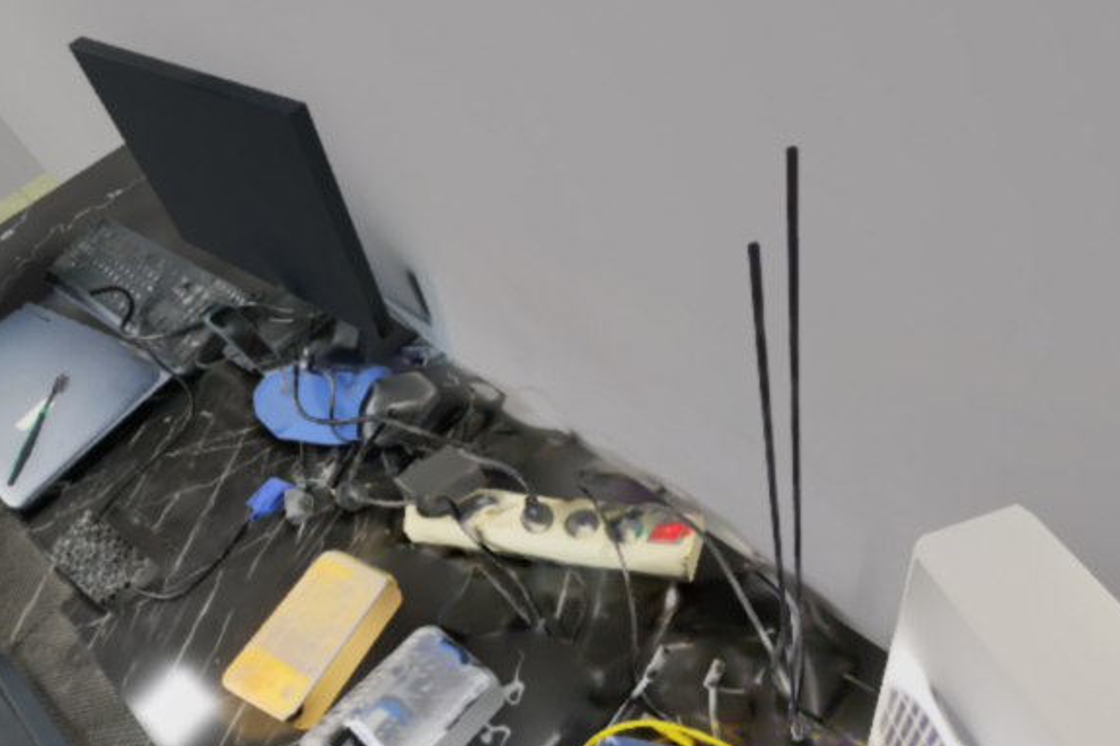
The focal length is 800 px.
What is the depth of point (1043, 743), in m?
0.321
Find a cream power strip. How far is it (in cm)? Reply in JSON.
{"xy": [507, 522], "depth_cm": 82.2}
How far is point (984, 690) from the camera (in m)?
0.359
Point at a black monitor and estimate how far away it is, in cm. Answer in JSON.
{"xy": [240, 195], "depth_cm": 95.7}
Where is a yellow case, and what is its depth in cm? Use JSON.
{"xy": [297, 635], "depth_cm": 79.5}
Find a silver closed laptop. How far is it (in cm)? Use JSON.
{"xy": [16, 355], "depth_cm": 119.4}
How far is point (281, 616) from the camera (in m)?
0.813
